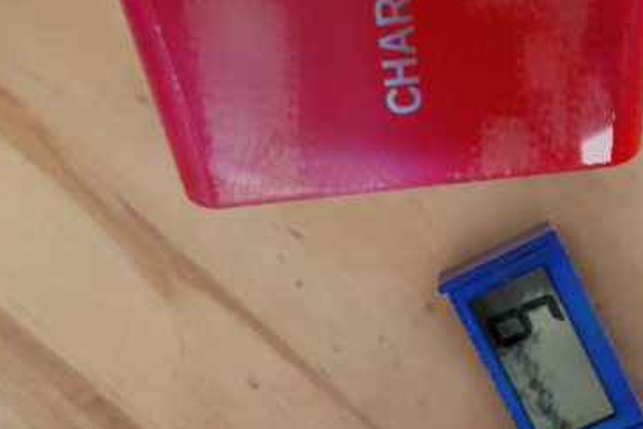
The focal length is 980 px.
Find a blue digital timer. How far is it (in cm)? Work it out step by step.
Position in the image: (526, 332)
Edge pixels: (490, 376), (600, 323)
Size in the image = sqrt((600 - 490)^2 + (376 - 323)^2) = 122 px
True size ≈ 3.2 cm
Distance from the camera = focal length * true size / size in the image = 980 * 3.2 / 122 = 25.7 cm
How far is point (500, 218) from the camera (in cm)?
26.3
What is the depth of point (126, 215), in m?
0.26
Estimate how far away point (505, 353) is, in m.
0.26
